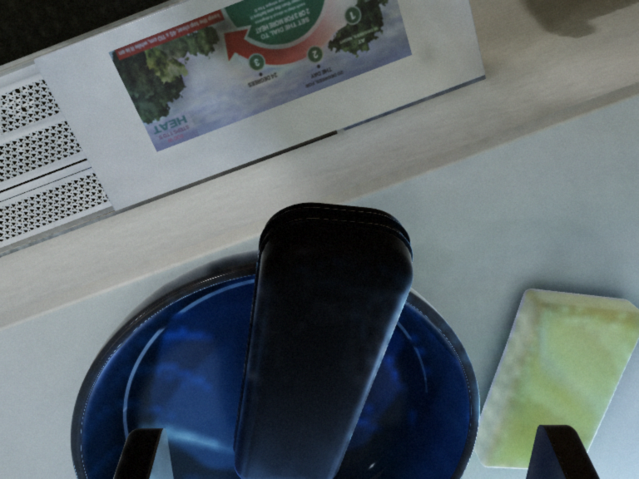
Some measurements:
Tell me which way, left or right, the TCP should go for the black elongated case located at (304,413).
left
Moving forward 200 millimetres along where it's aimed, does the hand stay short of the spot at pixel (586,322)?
no
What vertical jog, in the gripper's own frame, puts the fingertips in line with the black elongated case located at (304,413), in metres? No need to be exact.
down by 0.09 metres
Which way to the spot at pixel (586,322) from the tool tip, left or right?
right
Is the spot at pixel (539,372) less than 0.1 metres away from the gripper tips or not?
no
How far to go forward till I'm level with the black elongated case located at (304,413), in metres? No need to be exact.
0.10 metres
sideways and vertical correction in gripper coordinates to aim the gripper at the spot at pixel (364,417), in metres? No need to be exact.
right by 0.02 metres / down by 0.15 metres
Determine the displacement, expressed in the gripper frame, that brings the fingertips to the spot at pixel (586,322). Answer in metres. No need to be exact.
right by 0.14 metres / down by 0.09 metres / forward by 0.17 metres
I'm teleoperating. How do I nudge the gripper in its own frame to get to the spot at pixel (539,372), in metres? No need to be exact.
right by 0.12 metres / down by 0.12 metres / forward by 0.16 metres
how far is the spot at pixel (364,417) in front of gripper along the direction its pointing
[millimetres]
154 millimetres
